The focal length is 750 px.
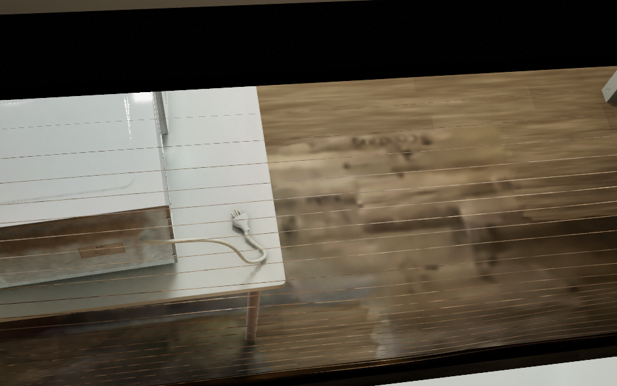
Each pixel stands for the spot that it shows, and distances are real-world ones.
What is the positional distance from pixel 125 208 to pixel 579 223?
1.67m

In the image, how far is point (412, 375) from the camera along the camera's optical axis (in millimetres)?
2102

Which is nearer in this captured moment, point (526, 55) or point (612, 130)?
point (526, 55)

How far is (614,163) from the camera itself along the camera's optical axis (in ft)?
8.15

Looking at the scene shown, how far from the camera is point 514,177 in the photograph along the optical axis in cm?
242.3

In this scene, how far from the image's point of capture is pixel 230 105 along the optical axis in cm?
155.1

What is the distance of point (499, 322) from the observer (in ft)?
7.21

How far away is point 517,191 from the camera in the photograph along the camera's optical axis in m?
2.40

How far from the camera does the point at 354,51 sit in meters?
0.71

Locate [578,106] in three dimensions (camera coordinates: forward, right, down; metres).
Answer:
(2.575, 0.925, -0.297)

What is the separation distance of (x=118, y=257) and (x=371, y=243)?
113.5 centimetres

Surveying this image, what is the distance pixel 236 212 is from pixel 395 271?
3.020ft

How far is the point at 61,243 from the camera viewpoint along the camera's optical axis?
116.5cm

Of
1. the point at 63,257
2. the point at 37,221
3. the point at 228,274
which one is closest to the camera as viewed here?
the point at 37,221

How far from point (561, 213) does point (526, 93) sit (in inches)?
17.90

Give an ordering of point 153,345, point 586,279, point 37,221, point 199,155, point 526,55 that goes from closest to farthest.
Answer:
point 526,55 < point 37,221 < point 199,155 < point 153,345 < point 586,279

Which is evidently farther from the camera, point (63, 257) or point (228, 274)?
point (228, 274)

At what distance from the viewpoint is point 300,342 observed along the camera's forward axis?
83.20 inches

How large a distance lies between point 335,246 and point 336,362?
348mm

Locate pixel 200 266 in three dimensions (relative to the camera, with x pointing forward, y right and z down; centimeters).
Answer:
(138.8, -19.8, 13.6)

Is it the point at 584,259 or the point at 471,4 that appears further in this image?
the point at 584,259

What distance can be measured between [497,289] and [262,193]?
1.05 m

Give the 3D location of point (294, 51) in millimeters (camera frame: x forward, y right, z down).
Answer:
(706, -13, -132)
